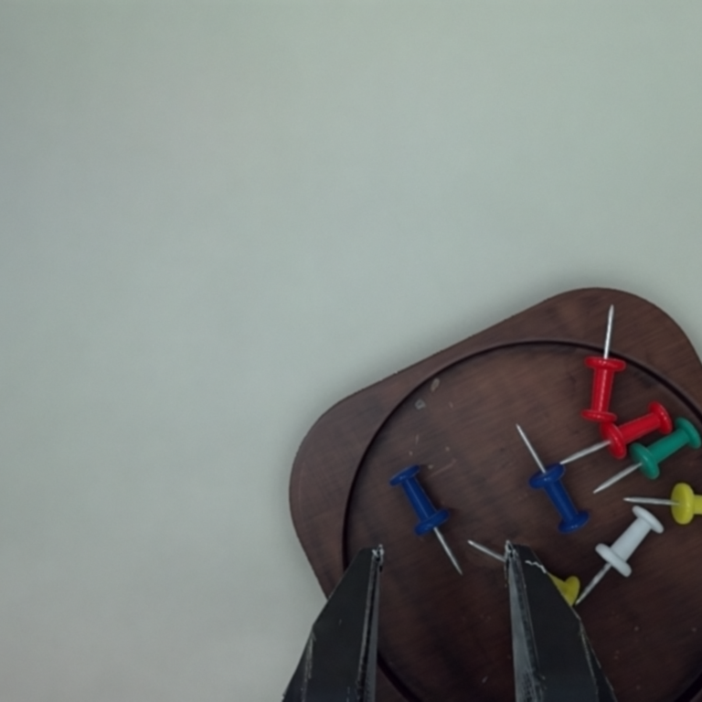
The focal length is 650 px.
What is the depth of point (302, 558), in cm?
14.7
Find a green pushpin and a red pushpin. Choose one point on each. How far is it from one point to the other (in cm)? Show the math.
Green pushpin: pixel (682, 425), depth: about 13.2 cm
Red pushpin: pixel (621, 436), depth: about 12.9 cm
Offset in the image plane: about 1.3 cm
Depth offset = 13.2 - 12.9 = 0.3 cm
Total distance = sqrt(offset in the image plane^2 + depth offset^2) = sqrt(1.3^2 + 0.3^2) = 1.3 cm
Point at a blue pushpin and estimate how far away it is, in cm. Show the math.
Position in the image: (571, 515)
Opposite edges: (522, 429), (575, 530)
Size in the image = sqrt((575 - 522)^2 + (530 - 429)^2) = 114 px
Actual size: about 2.2 cm
Distance from the camera = focal length * actual size / size in the image = 650 * 2.2 / 114 = 12.5 cm
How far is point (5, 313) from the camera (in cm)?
15.1
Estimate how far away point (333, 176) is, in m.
0.152
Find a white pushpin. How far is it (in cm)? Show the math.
Position in the image: (644, 525)
Opposite edges: (583, 598), (649, 512)
Size in the image = sqrt((649 - 583)^2 + (598 - 512)^2) = 108 px
Actual size: about 2.2 cm
Distance from the camera = focal length * actual size / size in the image = 650 * 2.2 / 108 = 13.2 cm
